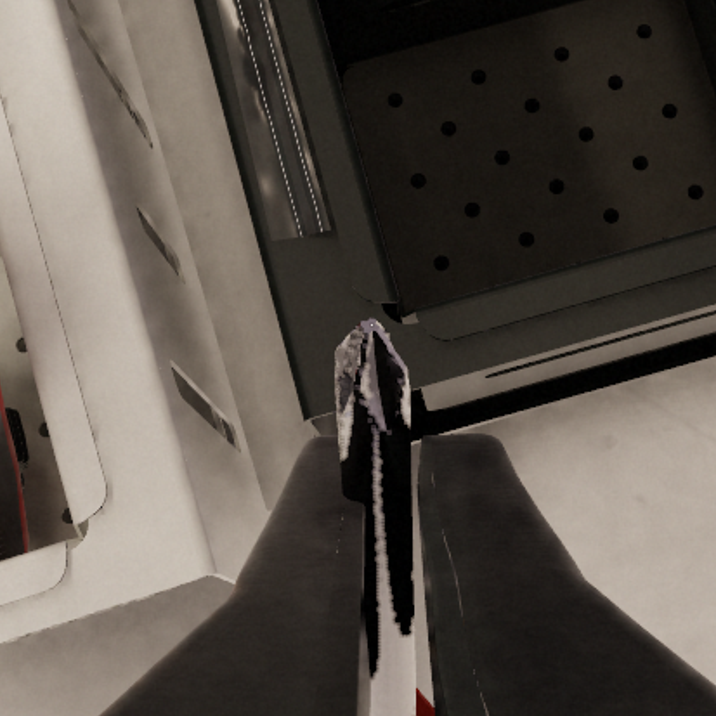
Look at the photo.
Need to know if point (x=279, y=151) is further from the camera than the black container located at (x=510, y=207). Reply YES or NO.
NO.

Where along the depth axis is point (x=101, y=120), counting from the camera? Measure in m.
Around 0.312 m.

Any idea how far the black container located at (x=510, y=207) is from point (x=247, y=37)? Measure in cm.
Close to 11.9 cm.

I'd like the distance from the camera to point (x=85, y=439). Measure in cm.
Its depth is about 28.5 cm.

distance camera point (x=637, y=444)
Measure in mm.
I'd estimate 411 mm.

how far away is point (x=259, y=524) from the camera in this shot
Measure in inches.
Close to 14.6 in.

